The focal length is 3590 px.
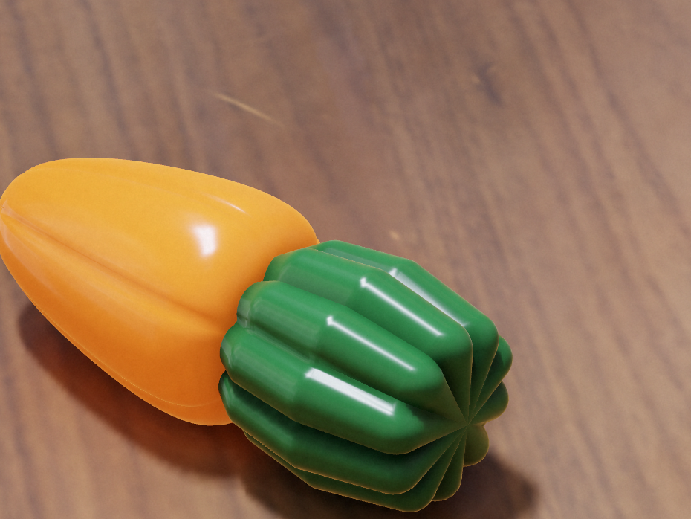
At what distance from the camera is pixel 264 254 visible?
56.9cm

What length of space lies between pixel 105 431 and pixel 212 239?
0.041m

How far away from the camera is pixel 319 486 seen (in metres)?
0.569

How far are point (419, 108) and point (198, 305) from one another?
118mm

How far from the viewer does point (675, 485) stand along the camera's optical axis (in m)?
0.584

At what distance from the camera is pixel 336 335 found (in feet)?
1.812

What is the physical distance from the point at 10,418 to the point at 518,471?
0.083m

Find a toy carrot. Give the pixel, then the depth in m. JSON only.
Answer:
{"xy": [245, 304], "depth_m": 0.564}

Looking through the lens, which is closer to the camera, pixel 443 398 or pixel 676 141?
pixel 443 398

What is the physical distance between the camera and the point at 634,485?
0.583 m

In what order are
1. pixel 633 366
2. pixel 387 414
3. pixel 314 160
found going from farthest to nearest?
pixel 314 160 > pixel 633 366 > pixel 387 414

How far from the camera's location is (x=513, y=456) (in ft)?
1.926

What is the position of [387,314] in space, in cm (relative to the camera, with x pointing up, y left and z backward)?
(-0.8, -0.6, -55.5)

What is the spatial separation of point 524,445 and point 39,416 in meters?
0.080

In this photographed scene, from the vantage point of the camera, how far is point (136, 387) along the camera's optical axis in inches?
22.86

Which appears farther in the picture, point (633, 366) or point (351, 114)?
point (351, 114)

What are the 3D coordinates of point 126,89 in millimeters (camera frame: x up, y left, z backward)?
(32, 41, -670)

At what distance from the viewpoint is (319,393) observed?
1.813 ft
